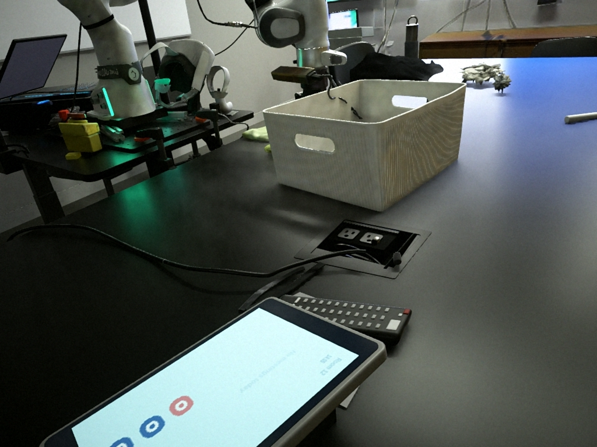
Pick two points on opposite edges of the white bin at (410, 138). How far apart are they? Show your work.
True size ≈ 43.6 cm
Edges: (269, 142), (459, 147)
Size in the image = √((459 - 269)² + (147 - 142)²) = 190 px
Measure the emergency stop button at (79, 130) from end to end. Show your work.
True size ≈ 10.1 cm
Edges: (74, 113), (87, 152)
Size in the image = √((87 - 74)² + (152 - 113)²) = 41 px
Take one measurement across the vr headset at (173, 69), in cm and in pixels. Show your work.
True size ≈ 21.2 cm
Edges: (160, 104), (185, 39)
Size in the image = √((185 - 160)² + (104 - 39)²) = 70 px
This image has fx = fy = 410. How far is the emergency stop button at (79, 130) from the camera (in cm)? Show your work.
Distance from the camera = focal length × true size / size in the image = 410 × 10.1 / 41 = 101.0 cm
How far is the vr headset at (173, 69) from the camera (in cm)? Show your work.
Distance from the camera = focal length × true size / size in the image = 410 × 21.2 / 70 = 124.2 cm
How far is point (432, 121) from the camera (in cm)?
82.8
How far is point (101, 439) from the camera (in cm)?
33.9
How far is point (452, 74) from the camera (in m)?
1.820
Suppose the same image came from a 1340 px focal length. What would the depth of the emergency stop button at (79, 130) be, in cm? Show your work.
Distance from the camera = focal length × true size / size in the image = 1340 × 10.1 / 41 = 330.1 cm
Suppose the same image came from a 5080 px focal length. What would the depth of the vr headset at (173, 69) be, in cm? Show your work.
Distance from the camera = focal length × true size / size in the image = 5080 × 21.2 / 70 = 1538.5 cm
